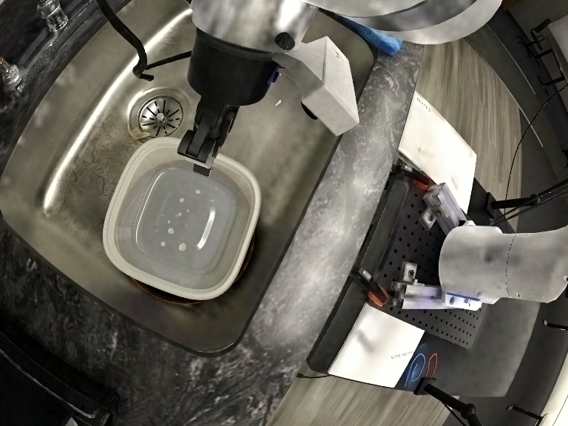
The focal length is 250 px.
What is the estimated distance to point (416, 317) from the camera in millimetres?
452

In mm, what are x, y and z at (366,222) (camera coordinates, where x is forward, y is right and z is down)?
(304, 103, 12)

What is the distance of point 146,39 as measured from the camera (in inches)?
13.72

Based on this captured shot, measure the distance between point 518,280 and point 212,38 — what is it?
47.1 centimetres

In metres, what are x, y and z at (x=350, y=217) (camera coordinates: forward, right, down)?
(0.298, 0.081, 0.006)

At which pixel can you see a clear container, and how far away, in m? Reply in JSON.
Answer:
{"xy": [146, 221], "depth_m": 0.299}

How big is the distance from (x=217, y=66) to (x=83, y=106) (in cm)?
33.1

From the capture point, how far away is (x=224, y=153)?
1.323 feet

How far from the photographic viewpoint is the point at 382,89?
0.331 m

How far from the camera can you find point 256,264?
0.371 metres

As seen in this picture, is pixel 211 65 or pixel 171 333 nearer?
pixel 211 65

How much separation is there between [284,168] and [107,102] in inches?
13.63

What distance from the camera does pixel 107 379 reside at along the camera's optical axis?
20.2 centimetres

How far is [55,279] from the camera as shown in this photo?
0.196 meters

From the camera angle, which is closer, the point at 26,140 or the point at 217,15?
the point at 217,15

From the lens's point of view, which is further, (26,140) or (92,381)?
(26,140)

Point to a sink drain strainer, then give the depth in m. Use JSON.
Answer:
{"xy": [154, 125], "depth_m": 0.395}

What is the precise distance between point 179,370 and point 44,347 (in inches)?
7.36

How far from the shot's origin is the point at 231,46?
0.147m
